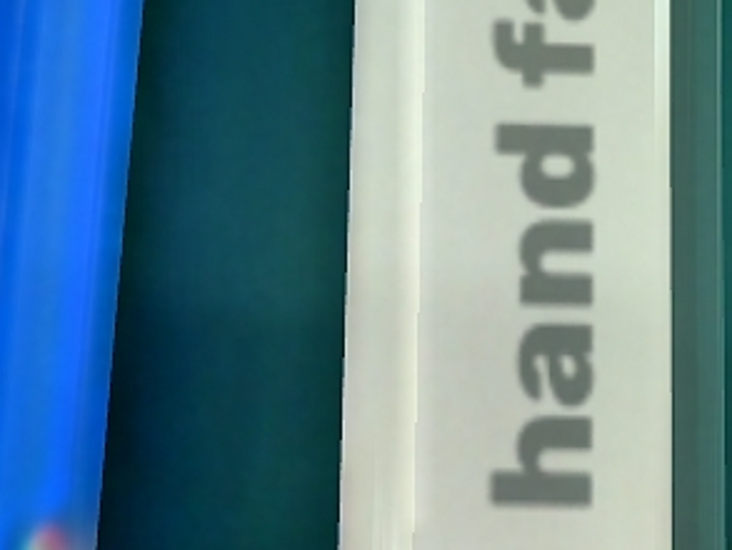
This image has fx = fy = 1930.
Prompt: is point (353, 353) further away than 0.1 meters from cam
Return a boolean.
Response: True

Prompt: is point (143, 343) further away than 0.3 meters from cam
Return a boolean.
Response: False

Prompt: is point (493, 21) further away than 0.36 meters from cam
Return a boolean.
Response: False

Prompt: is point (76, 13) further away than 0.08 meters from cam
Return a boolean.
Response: True

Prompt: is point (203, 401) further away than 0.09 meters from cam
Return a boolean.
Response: True

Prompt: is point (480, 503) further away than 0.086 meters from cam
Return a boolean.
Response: True

